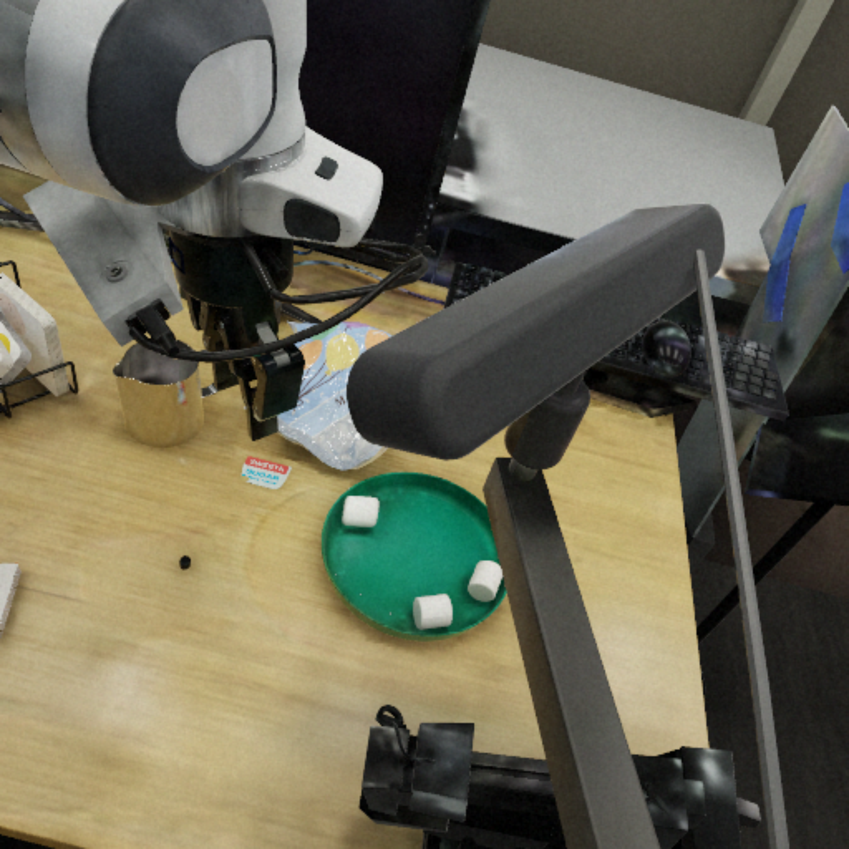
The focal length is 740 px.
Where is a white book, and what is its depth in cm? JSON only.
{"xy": [15, 350], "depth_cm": 69.2}
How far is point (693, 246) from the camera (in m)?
0.27
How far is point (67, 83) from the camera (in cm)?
26.5
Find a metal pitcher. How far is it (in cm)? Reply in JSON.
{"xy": [148, 398], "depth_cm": 70.1}
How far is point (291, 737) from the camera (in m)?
0.58
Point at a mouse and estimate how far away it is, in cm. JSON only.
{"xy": [672, 345], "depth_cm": 88.6}
